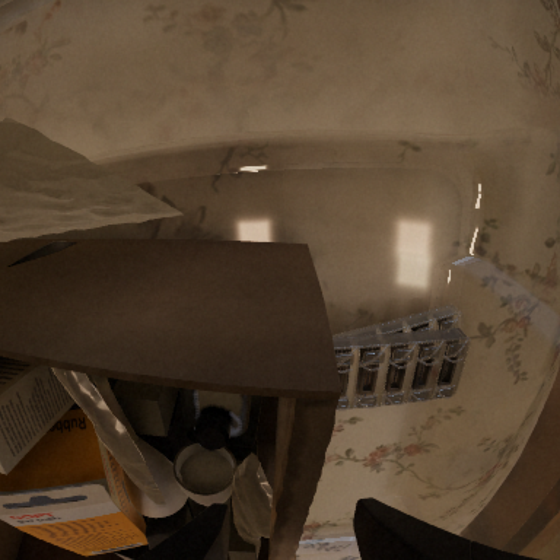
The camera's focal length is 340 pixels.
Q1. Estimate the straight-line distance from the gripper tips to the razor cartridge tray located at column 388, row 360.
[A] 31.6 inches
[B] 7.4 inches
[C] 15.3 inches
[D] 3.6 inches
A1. [D]

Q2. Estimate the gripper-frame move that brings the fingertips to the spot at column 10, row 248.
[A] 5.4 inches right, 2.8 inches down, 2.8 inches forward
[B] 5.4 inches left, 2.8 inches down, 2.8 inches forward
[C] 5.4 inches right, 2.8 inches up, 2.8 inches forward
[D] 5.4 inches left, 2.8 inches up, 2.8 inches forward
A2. [D]

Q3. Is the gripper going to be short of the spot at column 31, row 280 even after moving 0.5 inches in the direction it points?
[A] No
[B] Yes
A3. [B]

